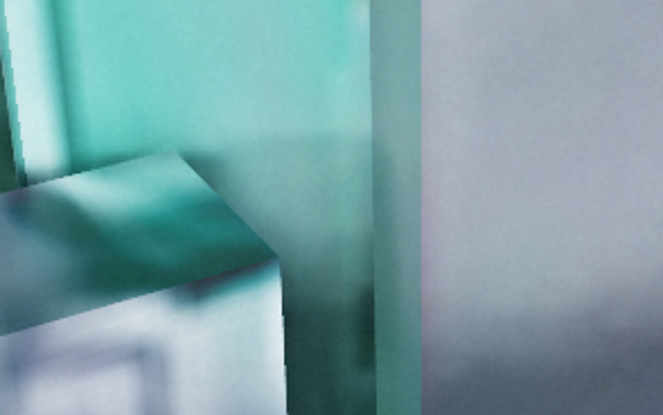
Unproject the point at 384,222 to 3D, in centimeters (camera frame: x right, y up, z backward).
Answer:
(0.3, -0.1, -9.0)

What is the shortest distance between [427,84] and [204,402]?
18 mm

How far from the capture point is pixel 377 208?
91mm

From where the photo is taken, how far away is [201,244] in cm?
7.9

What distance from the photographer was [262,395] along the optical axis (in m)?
0.08

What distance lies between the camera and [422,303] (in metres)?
0.09

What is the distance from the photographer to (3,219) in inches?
3.18

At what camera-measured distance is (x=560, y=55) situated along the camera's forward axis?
8.0 cm

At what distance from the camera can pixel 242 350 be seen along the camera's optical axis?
0.08m

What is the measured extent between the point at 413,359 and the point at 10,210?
23 mm

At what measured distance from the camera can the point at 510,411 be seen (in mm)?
90

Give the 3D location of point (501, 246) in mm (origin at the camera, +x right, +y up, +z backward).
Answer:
(8, -2, -85)

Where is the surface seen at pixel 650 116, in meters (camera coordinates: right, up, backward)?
(0.015, 0.004, -0.083)

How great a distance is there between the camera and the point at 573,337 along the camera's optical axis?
8.9cm
